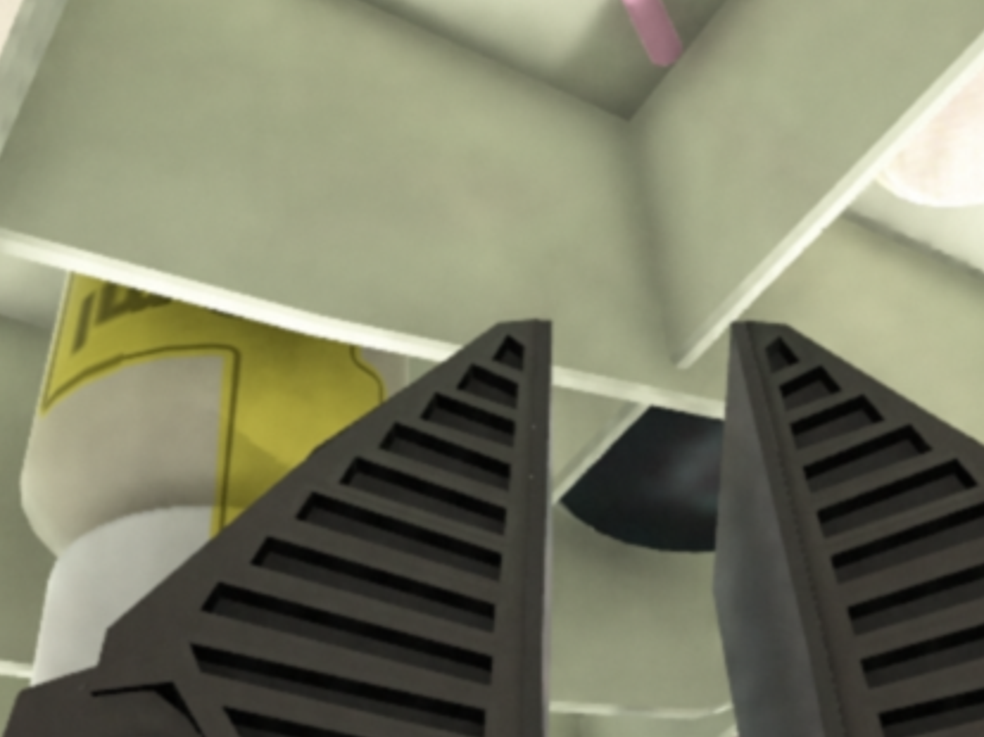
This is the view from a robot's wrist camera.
### After going 4 cm forward, am I still short of point column 740, row 215?
Options: No | Yes
Yes

### pointing line of jaws within 3 cm of point column 89, row 519
Options: Yes | No
No

### Compute the lateral displacement of point column 740, row 215 from the center of the fingertips.
Right by 1.5 cm.

### Point column 89, row 519 — depth?
Options: 8.2 cm | 16.6 cm | 4.0 cm
16.6 cm

